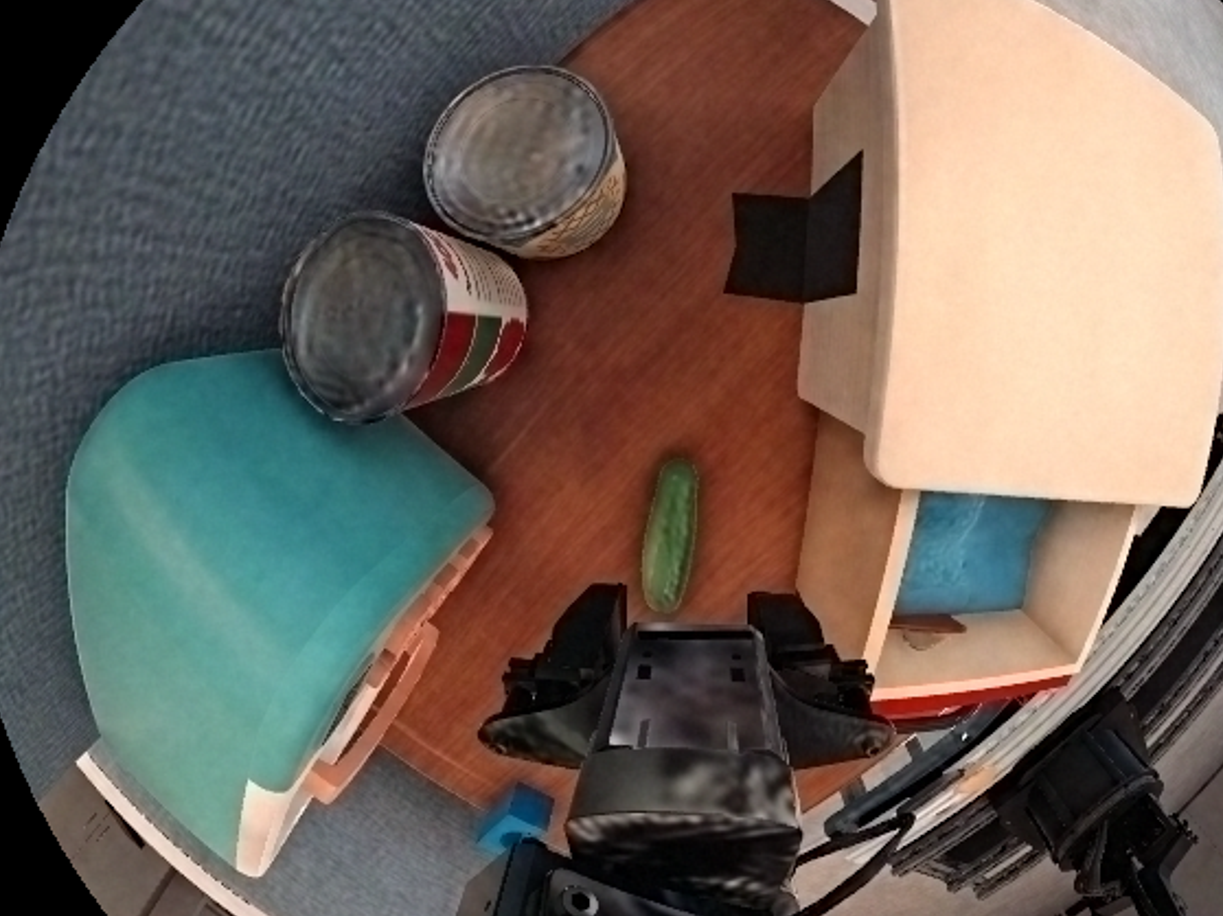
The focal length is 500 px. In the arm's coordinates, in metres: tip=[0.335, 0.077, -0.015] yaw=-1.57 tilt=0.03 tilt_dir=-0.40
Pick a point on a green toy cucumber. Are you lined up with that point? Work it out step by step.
Green toy cucumber: pixel (669, 513)
Where the gripper would land: (683, 551)
Error right in the picture ≈ -0.006 m
Error up in the picture ≈ 0.017 m
Picture right, in the arm's axes = (cos(yaw), sin(yaw)) = (cos(-1.57), sin(-1.57)) = (0.001, -1.000)
Picture up, in the arm's axes = (-sin(yaw), cos(yaw)) = (1.000, 0.001)
Move = error right * picture right + error up * picture up = -0.006 * (0.001, -1.000) + 0.017 * (1.000, 0.001) = (0.017, 0.006) m
New position = tip + move = (0.335, 0.077) + (0.017, 0.006) = (0.352, 0.083) m
Distance to move = sqrt(0.017^2 + 0.006^2) = 0.018 m
Lined up (within 0.02 m)? 0.018 < 0.02, so yes
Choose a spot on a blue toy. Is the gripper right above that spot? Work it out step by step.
Blue toy: pixel (529, 805)
Where the gripper would land: (683, 551)
Error right in the picture ≈ -0.099 m
Error up in the picture ≈ -0.188 m
Picture right, in the arm's axes = (cos(yaw), sin(yaw)) = (cos(-1.57), sin(-1.57)) = (0.001, -1.000)
Picture up, in the arm's axes = (-sin(yaw), cos(yaw)) = (1.000, 0.001)
Move = error right * picture right + error up * picture up = -0.099 * (0.001, -1.000) + (-0.188) * (1.000, 0.001) = (-0.188, 0.099) m
New position = tip + move = (0.335, 0.077) + (-0.188, 0.099) = (0.147, 0.176) m
Distance to move = sqrt((-0.188)^2 + 0.099^2) = 0.212 m
Lined up (within 0.02 m)? 0.212 >= 0.02, so no
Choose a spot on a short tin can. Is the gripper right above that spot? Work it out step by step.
Short tin can: pixel (542, 182)
Where the gripper would land: (683, 551)
Error right in the picture ≈ -0.045 m
Error up in the picture ≈ 0.139 m
Picture right, in the arm's axes = (cos(yaw), sin(yaw)) = (cos(-1.57), sin(-1.57)) = (0.001, -1.000)
Picture up, in the arm's axes = (-sin(yaw), cos(yaw)) = (1.000, 0.001)
Move = error right * picture right + error up * picture up = -0.045 * (0.001, -1.000) + 0.139 * (1.000, 0.001) = (0.139, 0.045) m
New position = tip + move = (0.335, 0.077) + (0.139, 0.045) = (0.474, 0.122) m
Distance to move = sqrt(0.139^2 + 0.045^2) = 0.146 m
Lined up (within 0.02 m)? 0.146 >= 0.02, so no
